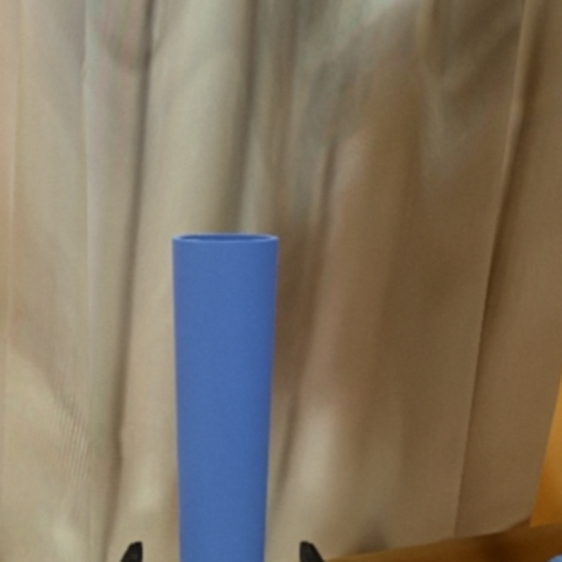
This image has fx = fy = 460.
Input: Guess how far the spot at column 189, row 437 is from the lens.
Output: ~8.9 cm.
Input: Camera distance of the spot at column 250, row 299?
Output: ~8.5 cm.
Input: Report the depth value at the spot at column 240, row 364.
Output: ~8.6 cm.
Input: Work out how far the spot at column 243, row 418 is from the camera's viewpoint.
Output: ~8.8 cm.
Input: distance from camera to the spot at column 219, row 412?
Output: ~8.6 cm.
Input: I'd like the distance from the camera to the spot at column 228, row 391.
Output: ~8.6 cm.
